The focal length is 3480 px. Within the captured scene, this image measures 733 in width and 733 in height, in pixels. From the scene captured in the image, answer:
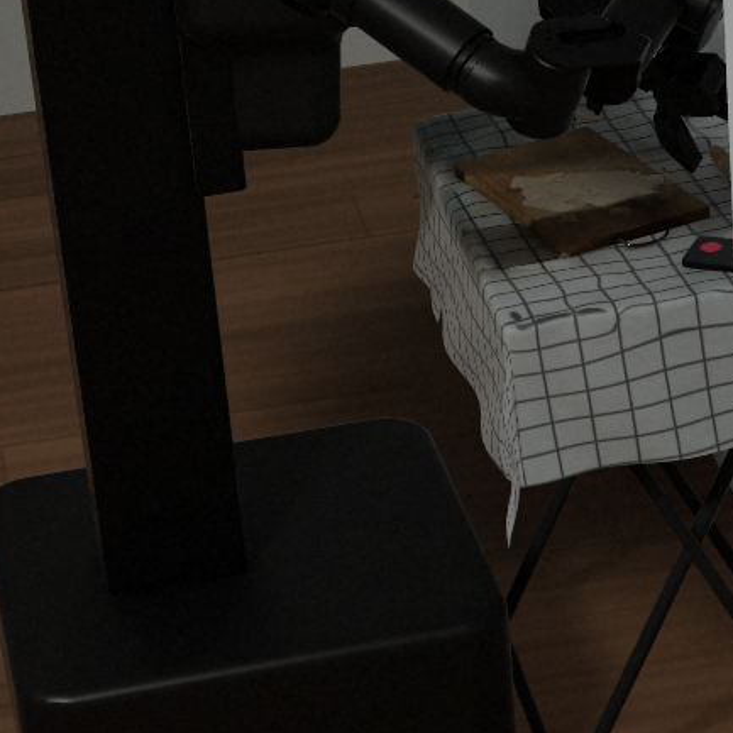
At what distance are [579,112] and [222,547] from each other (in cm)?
73.5

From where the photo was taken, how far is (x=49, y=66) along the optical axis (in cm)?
406.6

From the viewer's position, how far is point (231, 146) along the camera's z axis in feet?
13.56

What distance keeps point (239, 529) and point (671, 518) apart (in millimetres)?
546

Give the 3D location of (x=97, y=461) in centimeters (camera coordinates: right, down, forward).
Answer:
(-33.3, 11.7, 431.0)

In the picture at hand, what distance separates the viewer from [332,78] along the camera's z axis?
412.7 centimetres

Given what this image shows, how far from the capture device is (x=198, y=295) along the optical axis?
166.71 inches

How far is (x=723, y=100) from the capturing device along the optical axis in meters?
4.11

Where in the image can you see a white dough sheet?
(591, 185)

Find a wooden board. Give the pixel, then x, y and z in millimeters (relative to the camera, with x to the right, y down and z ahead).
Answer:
(574, 241), at (252, -151, 4207)

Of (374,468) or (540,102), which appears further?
(374,468)

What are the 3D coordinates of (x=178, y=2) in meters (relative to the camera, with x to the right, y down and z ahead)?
(-0.219, -0.423, 4.037)

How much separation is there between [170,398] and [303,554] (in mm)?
305

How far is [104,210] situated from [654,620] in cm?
86.7

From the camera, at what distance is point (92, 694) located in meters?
4.21

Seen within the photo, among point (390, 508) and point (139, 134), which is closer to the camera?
point (139, 134)

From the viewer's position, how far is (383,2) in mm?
3824

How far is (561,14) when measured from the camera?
4.42 meters
